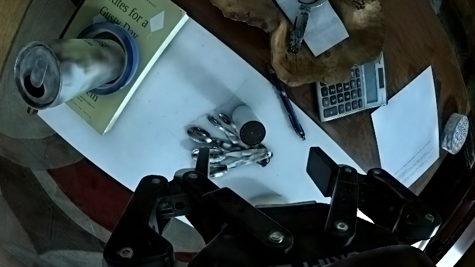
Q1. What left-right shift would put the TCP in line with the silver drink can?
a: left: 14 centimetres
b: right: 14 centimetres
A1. a

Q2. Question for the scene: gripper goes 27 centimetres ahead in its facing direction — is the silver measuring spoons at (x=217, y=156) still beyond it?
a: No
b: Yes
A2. a

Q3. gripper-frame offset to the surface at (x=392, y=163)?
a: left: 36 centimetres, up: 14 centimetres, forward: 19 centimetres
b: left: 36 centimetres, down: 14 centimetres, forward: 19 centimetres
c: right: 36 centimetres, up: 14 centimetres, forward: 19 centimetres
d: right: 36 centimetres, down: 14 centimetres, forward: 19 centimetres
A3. d

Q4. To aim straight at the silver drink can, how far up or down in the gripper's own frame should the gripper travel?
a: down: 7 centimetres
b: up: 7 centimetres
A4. b

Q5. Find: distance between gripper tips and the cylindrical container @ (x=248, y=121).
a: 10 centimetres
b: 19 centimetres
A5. a

